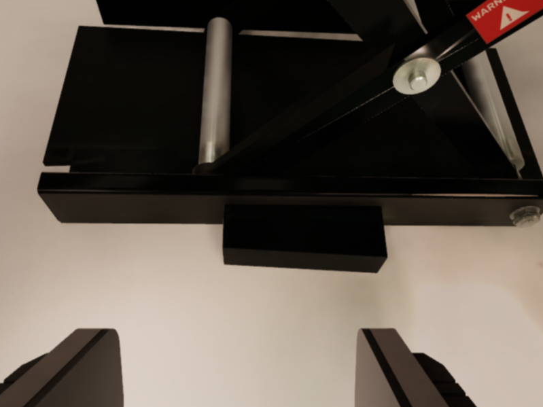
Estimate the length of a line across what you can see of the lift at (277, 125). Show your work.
Actual span ≈ 39.3 cm
Endpoints: (52, 125), (524, 125)
Span in pixels = 524 − 52 = 472 px
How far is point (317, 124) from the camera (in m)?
0.282
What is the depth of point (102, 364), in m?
0.083
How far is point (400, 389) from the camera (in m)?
0.065
